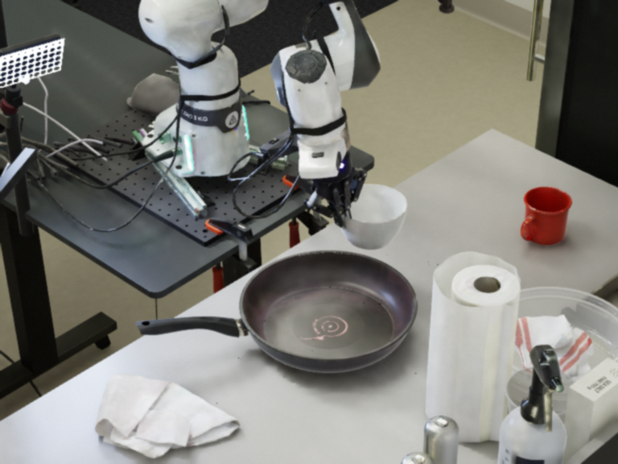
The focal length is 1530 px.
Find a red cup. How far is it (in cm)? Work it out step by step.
Position in the image: (548, 223)
Edges: (542, 244), (549, 187)
Size in the image = sqrt((549 - 542)^2 + (244 - 187)^2) = 57 px
Real size: about 11.4 cm
Distance = focal length * real size / size in the image = 1530 * 11.4 / 57 = 306.0 cm
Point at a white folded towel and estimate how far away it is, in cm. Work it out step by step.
Position in the image: (178, 414)
Edges: (101, 399), (219, 439)
Size in the image = sqrt((219 - 101)^2 + (439 - 399)^2) = 125 px
Real size: about 20.9 cm
Distance = focal length * real size / size in the image = 1530 * 20.9 / 125 = 255.8 cm
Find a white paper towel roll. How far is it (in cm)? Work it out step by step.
Position in the image: (480, 342)
Edges: (466, 442), (478, 252)
Size in the image = sqrt((478 - 466)^2 + (442 - 252)^2) = 190 px
Real size: about 30.8 cm
Distance = focal length * real size / size in the image = 1530 * 30.8 / 190 = 248.0 cm
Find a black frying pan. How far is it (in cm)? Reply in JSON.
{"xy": [302, 297], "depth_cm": 279.2}
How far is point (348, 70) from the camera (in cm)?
256.0
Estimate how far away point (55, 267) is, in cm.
440.5
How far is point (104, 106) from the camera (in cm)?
326.7
